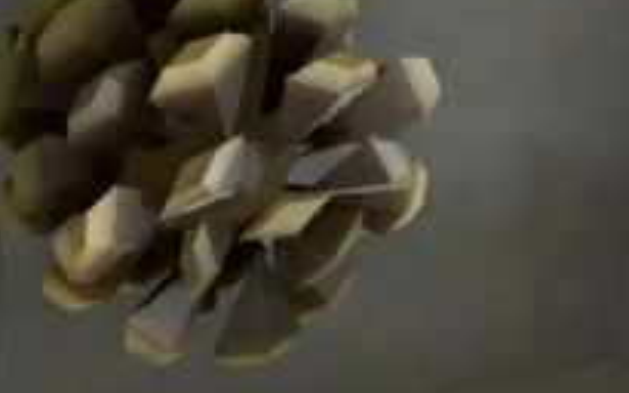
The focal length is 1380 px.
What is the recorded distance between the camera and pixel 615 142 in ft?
0.71

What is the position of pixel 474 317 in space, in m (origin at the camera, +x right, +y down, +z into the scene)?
(0.025, 0.019, 0.215)

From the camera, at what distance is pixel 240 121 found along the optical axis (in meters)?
0.14

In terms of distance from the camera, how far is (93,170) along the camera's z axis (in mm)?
144

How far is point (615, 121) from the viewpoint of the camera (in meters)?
0.21

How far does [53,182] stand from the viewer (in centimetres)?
14.2

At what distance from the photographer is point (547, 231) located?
0.708ft

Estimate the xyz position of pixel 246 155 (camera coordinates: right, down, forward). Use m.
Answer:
(-0.007, -0.004, 0.145)

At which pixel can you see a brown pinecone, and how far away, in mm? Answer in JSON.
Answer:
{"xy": [124, 75], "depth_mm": 134}

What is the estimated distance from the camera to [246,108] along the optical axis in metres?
0.14

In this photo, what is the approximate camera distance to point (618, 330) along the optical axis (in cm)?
23.0
